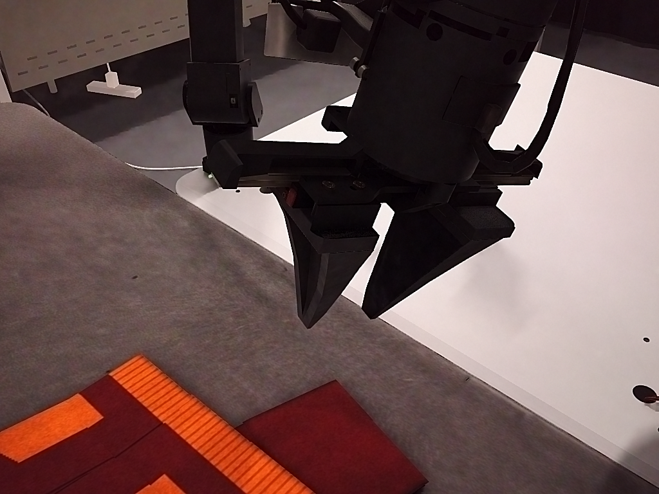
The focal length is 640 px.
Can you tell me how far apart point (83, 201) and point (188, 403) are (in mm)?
362

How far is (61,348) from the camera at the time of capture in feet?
1.902

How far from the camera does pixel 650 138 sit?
0.899 m

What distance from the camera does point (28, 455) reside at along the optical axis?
0.474m

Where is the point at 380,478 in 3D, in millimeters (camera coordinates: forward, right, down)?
(469, 37, 169)

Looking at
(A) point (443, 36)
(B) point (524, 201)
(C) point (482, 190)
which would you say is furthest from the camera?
(B) point (524, 201)

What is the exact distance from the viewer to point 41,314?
0.616 metres

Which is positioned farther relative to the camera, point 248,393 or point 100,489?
point 248,393

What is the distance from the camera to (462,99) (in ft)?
0.742

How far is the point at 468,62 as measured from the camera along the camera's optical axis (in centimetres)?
22.1

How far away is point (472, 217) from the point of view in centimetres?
28.5

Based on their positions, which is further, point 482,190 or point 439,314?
point 439,314

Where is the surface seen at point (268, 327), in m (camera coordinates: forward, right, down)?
(0.605, -0.057, 0.076)

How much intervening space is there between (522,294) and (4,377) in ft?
1.594

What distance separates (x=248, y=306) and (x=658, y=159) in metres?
0.591

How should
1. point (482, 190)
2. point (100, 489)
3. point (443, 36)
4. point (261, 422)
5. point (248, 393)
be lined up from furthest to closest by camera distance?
point (248, 393)
point (261, 422)
point (100, 489)
point (482, 190)
point (443, 36)

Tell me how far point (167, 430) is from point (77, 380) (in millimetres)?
107

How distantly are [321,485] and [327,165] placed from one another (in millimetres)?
293

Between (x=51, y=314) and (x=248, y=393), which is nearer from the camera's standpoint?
(x=248, y=393)

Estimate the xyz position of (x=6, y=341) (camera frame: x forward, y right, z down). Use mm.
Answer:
(586, -295, 86)

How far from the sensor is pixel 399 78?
0.231m

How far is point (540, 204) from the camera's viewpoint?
2.524 ft

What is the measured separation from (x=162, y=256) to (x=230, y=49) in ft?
0.778
